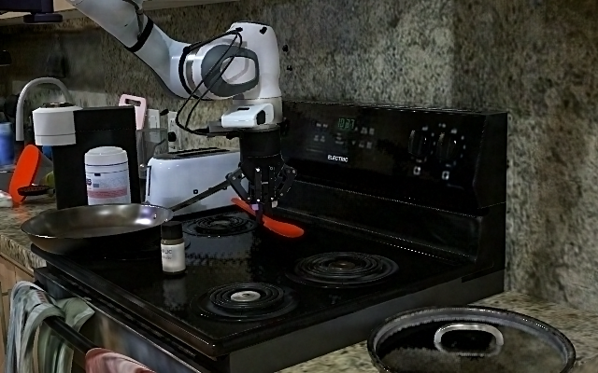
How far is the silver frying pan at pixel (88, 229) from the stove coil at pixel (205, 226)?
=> around 0.26 m
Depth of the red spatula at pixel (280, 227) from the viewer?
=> around 1.33 m
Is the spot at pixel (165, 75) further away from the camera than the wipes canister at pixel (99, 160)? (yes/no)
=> no
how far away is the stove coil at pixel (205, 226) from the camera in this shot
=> around 1.73 m
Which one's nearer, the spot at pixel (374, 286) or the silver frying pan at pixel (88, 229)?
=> the spot at pixel (374, 286)
